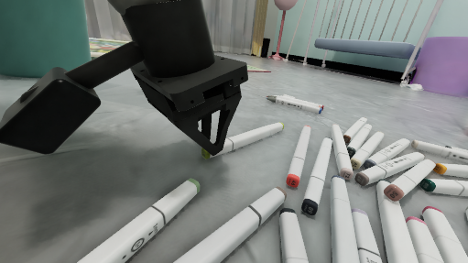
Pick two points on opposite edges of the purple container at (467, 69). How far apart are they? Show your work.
True size ≈ 33.9 cm
Edges: (457, 96), (464, 36)
Apparent size = √((464 - 457)² + (96 - 36)²) = 60 px
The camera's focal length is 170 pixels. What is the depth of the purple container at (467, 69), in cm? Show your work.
Distance from the camera = focal length × true size / apparent size = 170 × 33.9 / 60 = 96.0 cm
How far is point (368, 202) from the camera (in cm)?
17.6
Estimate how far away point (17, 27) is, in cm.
34.6
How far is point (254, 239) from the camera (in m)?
0.128
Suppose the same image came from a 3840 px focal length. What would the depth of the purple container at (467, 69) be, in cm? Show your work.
Distance from the camera = focal length × true size / apparent size = 3840 × 33.9 / 60 = 2169.6 cm
